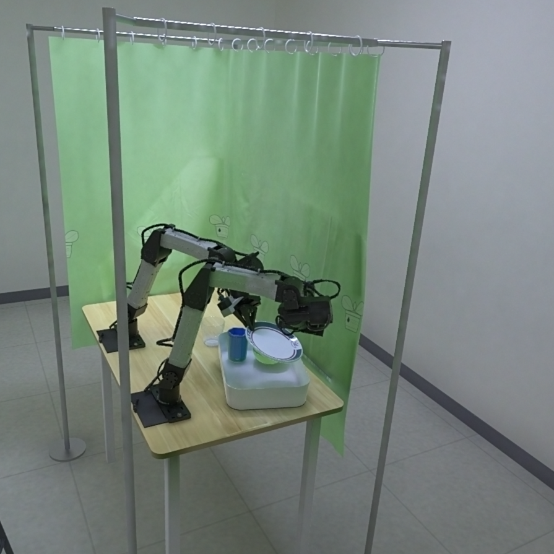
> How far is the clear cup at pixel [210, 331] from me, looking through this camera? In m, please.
about 2.00 m
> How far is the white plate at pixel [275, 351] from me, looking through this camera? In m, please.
about 1.71 m
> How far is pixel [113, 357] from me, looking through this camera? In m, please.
about 1.92 m
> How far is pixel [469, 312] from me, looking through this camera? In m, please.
about 2.85 m
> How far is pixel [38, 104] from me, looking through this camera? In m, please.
about 2.03 m
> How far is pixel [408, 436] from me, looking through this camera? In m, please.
about 2.83 m
